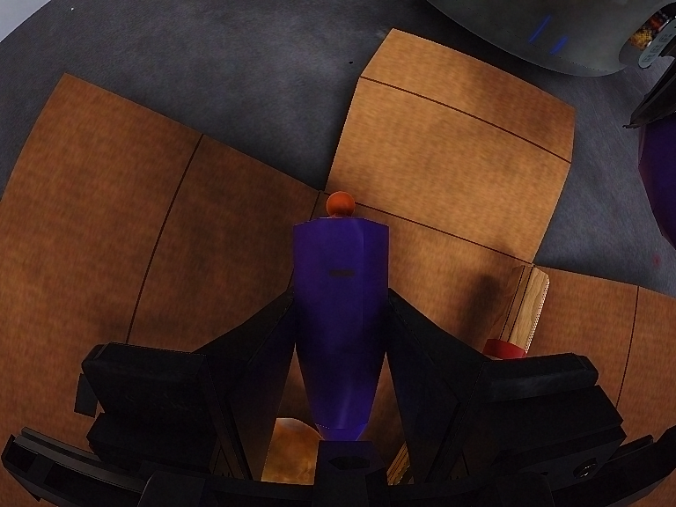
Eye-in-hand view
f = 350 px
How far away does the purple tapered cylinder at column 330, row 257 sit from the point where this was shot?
Along the camera's viewing axis, the purple tapered cylinder at column 330, row 257 is 110 mm out.
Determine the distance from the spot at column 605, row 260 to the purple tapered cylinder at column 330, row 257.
The Euclidean distance from the spot at column 605, row 260 to the purple tapered cylinder at column 330, row 257 measures 195 mm.
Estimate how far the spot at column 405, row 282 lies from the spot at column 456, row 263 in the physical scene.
The Euclidean distance from the spot at column 456, row 263 to the spot at column 405, row 282 measures 30 mm.
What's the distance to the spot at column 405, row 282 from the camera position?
Relative to the camera, the spot at column 405, row 282 sits at a depth of 167 mm.
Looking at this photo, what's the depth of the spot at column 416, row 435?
From the viewpoint of this photo, the spot at column 416, row 435 is 86 mm away.
